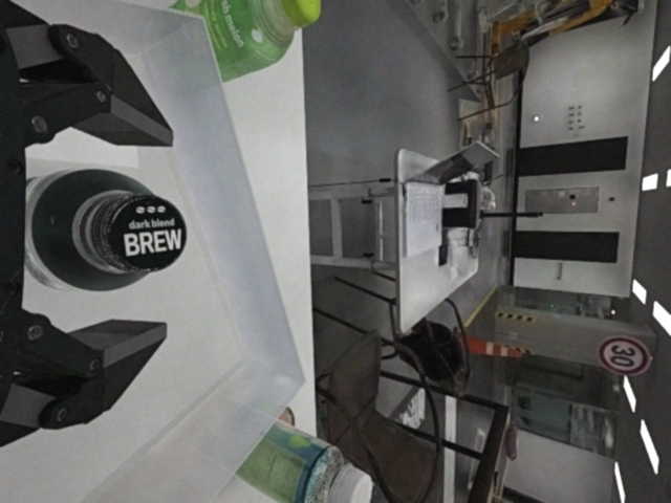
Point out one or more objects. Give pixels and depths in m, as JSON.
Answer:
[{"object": "chair", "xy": [359, 389], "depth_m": 1.408}]

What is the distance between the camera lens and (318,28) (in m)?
1.684

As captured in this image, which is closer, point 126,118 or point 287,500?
point 126,118

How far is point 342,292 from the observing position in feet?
6.590

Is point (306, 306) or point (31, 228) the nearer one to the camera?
point (31, 228)

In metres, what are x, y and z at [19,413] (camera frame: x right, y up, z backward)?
(-0.083, -0.042, -0.085)

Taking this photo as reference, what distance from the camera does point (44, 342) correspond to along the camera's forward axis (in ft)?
0.285

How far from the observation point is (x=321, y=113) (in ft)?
5.716

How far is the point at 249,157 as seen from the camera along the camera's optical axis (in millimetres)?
372

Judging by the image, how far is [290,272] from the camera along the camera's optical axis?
443 millimetres

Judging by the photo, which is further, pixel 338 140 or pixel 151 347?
pixel 338 140

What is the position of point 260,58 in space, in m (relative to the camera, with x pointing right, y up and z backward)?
(-0.055, 0.141, -0.236)

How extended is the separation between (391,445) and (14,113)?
163.6cm

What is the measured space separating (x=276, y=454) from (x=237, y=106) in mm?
344

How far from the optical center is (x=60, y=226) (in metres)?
0.151

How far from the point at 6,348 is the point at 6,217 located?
0.026m

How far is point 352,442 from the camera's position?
138.6 centimetres

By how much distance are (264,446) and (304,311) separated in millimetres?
210
